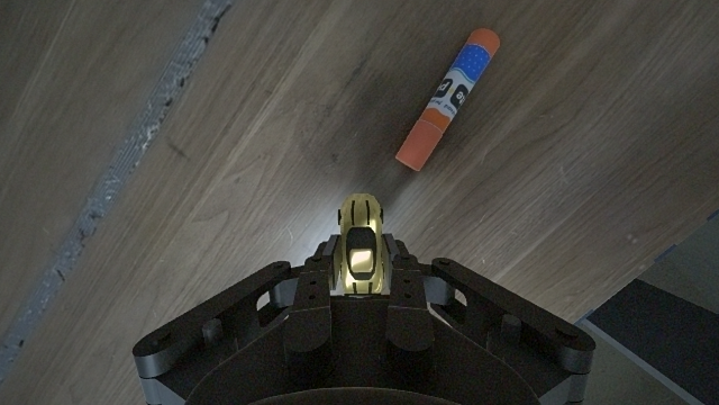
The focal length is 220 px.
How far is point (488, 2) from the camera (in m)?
0.177
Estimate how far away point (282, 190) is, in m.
0.211
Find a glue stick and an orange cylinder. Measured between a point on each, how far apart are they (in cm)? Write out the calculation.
Glue stick: at (455, 78), depth ≈ 16.9 cm
Orange cylinder: at (429, 134), depth ≈ 17.6 cm
Gap across the image ≈ 4.5 cm
Depth gap = 17.6 - 16.9 = 0.7 cm
Distance = √(gap across the image² + depth gap²) = √(4.5² + 0.7²) = 4.6 cm
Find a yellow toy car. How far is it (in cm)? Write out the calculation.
Position in the image: (357, 237)
Opposite edges: (341, 245), (380, 244)
Size in the image = √((380 - 341)² + (245 - 244)²) = 39 px
Actual size ≈ 2.7 cm
Distance = focal length × actual size / size in the image = 220 × 2.7 / 39 = 15.2 cm
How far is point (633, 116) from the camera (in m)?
0.195
